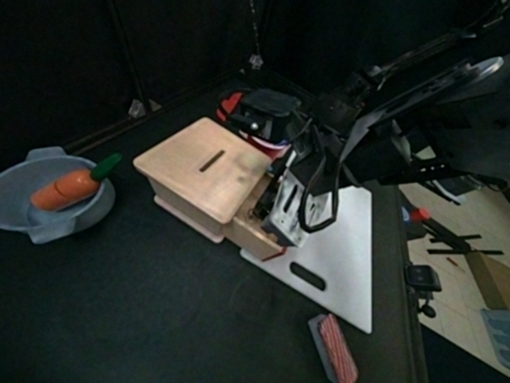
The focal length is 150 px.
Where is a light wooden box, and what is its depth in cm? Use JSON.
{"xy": [206, 199], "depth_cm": 19.7}
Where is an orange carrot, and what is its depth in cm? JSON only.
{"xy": [87, 184], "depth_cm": 21.8}
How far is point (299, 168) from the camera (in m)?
0.158
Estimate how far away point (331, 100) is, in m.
0.545
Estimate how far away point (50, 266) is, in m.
0.207
